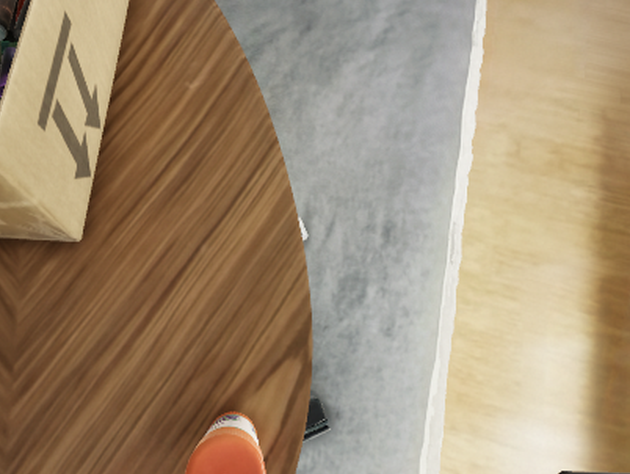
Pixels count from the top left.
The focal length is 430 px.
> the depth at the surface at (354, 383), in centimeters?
roughly 72.3 centimeters
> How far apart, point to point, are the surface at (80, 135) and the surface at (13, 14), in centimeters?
roughly 7.6 centimeters
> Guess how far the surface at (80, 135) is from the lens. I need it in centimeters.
roughly 23.7 centimeters
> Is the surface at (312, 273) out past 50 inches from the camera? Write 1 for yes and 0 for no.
0
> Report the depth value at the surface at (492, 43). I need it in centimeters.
roughly 165.6 centimeters
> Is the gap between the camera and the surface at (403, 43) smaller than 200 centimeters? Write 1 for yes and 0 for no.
1
